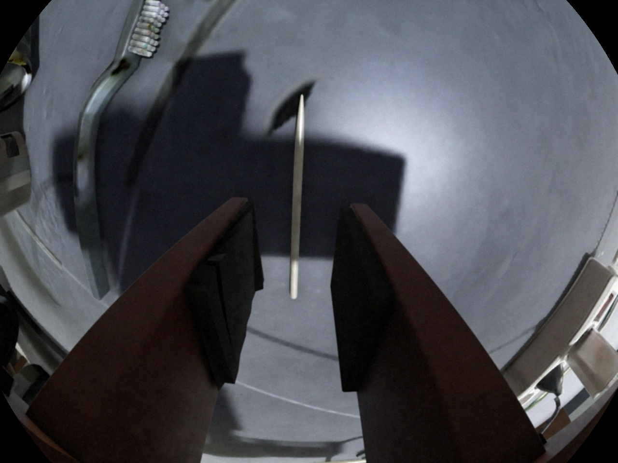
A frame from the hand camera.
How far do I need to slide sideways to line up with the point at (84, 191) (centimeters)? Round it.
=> It's 10 centimeters left.
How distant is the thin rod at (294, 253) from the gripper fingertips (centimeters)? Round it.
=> Looks like 3 centimeters.
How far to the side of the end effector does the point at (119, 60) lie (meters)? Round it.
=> 0.07 meters left.
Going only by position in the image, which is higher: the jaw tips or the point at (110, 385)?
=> In the image, the jaw tips appear higher than the point at (110, 385).
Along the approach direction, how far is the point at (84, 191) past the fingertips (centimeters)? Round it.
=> 2 centimeters along the approach axis.
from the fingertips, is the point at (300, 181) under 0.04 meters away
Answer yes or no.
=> Yes
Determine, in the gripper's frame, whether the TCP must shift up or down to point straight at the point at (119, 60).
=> Go up.
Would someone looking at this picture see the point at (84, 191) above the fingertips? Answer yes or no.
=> Yes.
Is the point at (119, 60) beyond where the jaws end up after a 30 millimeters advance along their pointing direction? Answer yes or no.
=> No
